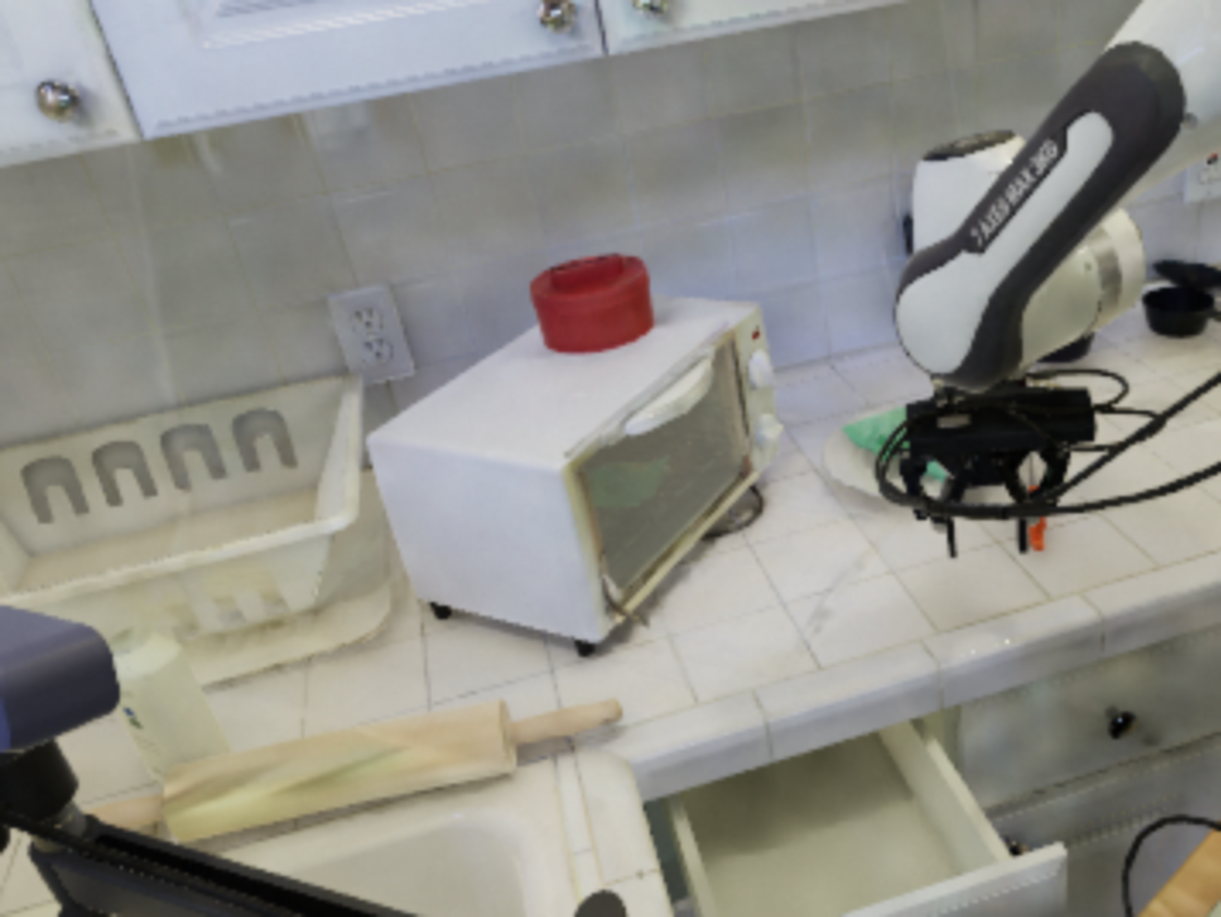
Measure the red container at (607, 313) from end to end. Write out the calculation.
Real size ≈ 11.3 cm
Edges: (537, 312), (649, 296)
Size in pixels = √((649 - 537)² + (312 - 296)²) = 113 px
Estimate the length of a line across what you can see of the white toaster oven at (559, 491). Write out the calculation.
Real size ≈ 41.1 cm
Edges: (396, 546), (775, 419)
Size in pixels = √((775 - 396)² + (546 - 419)²) = 400 px
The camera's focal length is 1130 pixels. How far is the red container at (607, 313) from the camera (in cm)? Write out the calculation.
Distance = focal length · real size / size in pixels = 1130 · 11.3 / 113 = 113.0 cm
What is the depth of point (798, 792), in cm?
110.8
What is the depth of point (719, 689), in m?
0.976
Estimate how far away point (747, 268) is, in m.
1.427
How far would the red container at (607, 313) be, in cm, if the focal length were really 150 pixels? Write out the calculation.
Distance = focal length · real size / size in pixels = 150 · 11.3 / 113 = 15.0 cm
